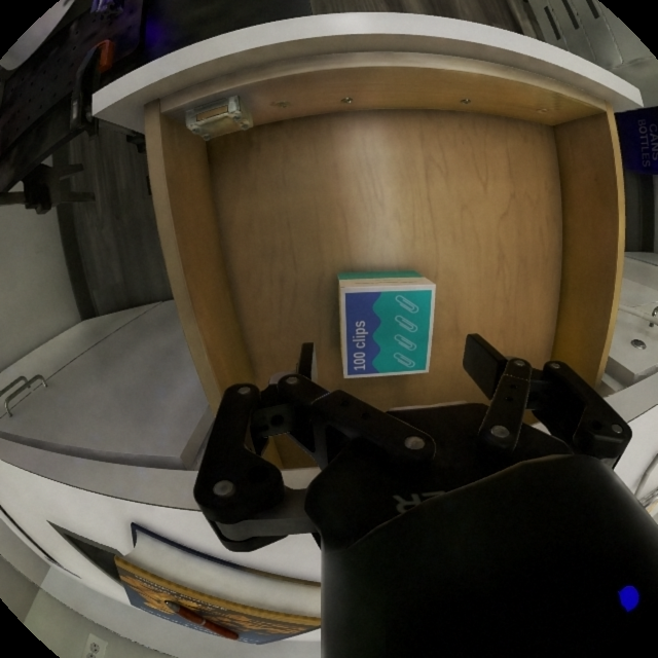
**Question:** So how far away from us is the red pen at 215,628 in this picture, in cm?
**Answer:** 17cm

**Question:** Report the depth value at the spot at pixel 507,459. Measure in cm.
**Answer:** 7cm

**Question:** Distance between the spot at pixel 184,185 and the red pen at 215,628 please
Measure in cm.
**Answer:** 41cm

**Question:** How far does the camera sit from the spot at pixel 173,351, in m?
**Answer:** 0.43m

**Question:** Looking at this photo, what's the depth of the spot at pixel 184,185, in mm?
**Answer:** 176mm

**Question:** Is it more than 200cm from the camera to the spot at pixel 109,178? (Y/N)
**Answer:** N

